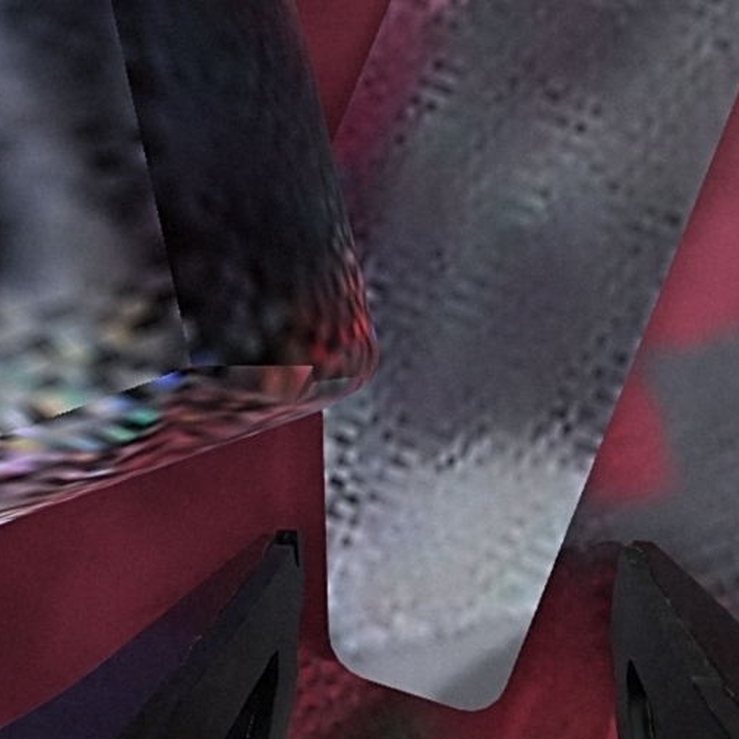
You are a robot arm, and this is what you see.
- camera to pixel x=346, y=435 distance pls
In inches, please.
= 3.5
- Report the point-to-point distance between pixel x=460, y=161 and pixel x=199, y=638. In inches, please.
= 2.2
- How far is pixel x=616, y=310 from me, looking through this camera (inches)?
= 3.3
- pixel x=245, y=388 or pixel x=672, y=73 nearer to camera
= pixel x=245, y=388
